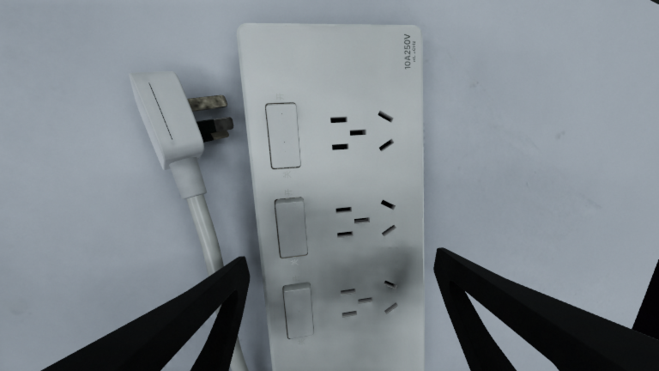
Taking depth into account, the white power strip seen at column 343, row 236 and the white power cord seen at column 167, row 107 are 0.096m apart.
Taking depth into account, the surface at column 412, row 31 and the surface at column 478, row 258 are 0.147m apart.
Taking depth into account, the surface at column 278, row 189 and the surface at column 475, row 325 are 0.098m apart.
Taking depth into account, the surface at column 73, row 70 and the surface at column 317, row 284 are 0.162m apart.
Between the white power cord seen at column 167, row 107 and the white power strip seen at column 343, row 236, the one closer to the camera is the white power cord.
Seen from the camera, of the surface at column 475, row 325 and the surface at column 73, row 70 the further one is the surface at column 73, row 70.
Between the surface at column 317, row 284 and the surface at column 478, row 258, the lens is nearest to the surface at column 317, row 284.
